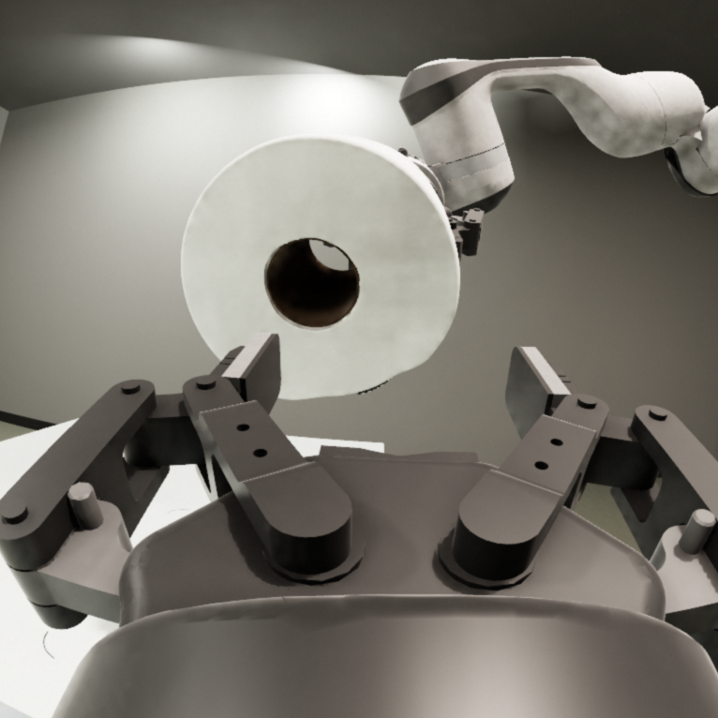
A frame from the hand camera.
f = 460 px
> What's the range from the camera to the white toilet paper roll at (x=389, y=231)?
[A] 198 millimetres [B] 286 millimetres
A
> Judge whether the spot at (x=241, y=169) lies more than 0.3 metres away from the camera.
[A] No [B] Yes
A
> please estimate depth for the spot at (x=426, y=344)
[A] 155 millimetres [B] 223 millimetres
B
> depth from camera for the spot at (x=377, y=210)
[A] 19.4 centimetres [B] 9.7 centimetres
A
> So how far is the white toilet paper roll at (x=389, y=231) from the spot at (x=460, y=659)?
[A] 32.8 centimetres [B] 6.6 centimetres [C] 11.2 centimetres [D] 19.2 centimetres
D
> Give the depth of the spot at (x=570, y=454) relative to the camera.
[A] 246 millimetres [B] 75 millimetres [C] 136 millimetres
B
